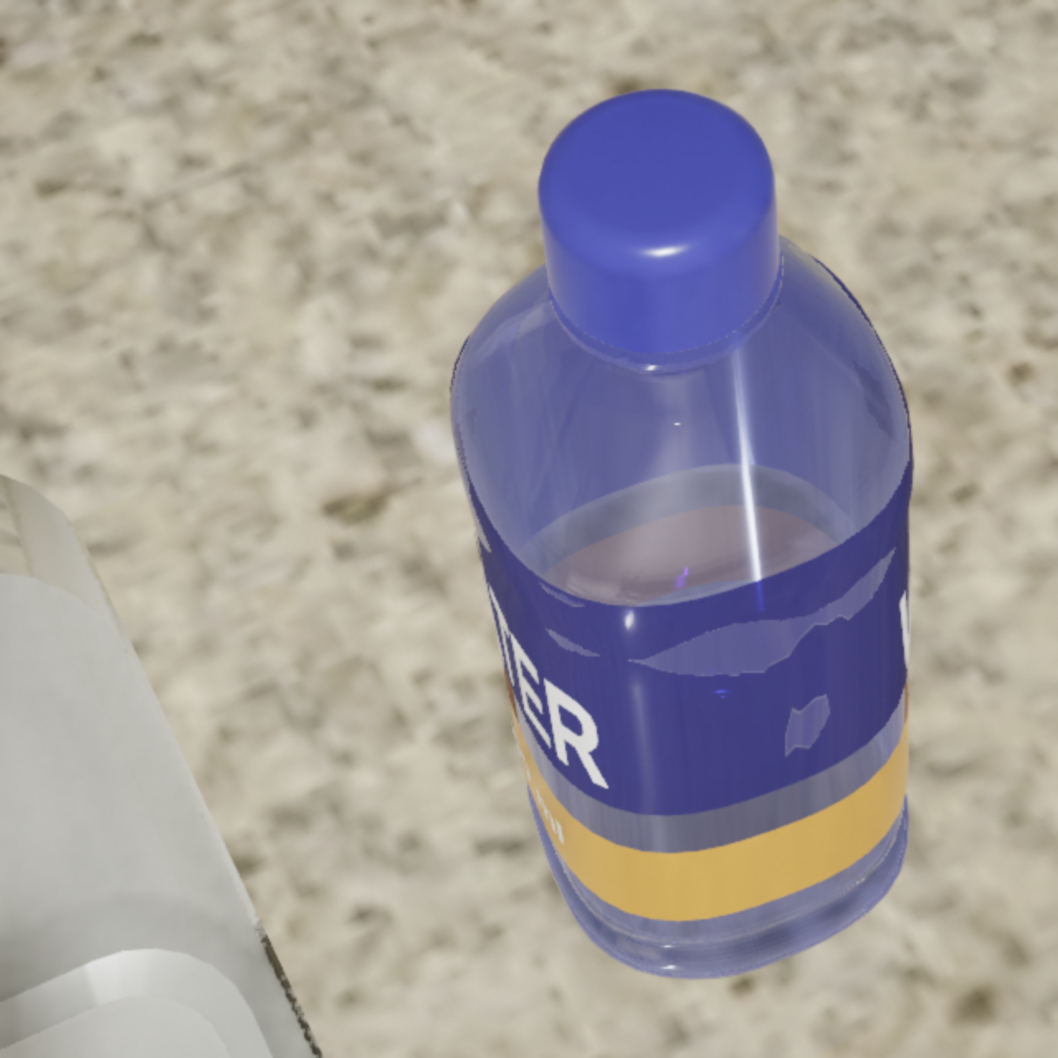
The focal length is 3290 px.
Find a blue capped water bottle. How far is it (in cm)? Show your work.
Location: (673, 566)
Edges: (499, 644), (910, 569)
Apparent span = sqrt((910 - 499)^2 + (644 - 569)^2) = 418 px
Actual span ≈ 6.2 cm
Distance from the camera = focal length * actual span / apparent span = 3290 * 6.2 / 418 = 48.8 cm
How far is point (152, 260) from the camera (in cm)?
65.3
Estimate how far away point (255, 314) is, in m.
0.643
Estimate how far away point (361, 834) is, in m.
0.576
